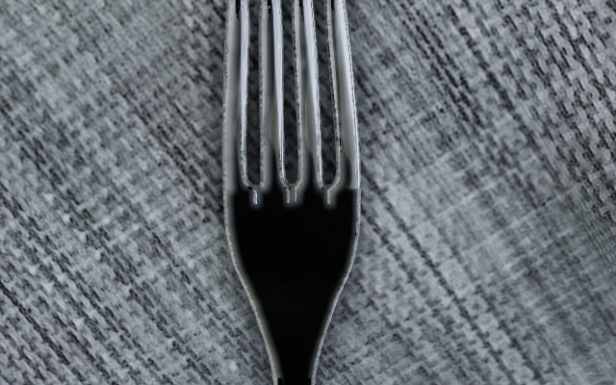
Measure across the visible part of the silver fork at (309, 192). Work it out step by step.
Actual size: about 2.3 cm
Edge pixels: (223, 192), (360, 192)
Size in pixels = 360 - 223 = 137 px
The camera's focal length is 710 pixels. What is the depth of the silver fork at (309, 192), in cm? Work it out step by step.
Depth = focal length * actual size / size in pixels = 710 * 2.3 / 137 = 11.9 cm
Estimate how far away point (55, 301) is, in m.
0.131
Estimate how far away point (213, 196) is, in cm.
12.6
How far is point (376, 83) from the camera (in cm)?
12.0
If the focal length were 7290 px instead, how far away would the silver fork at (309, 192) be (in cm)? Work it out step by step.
Depth = focal length * actual size / size in pixels = 7290 * 2.3 / 137 = 122.4 cm
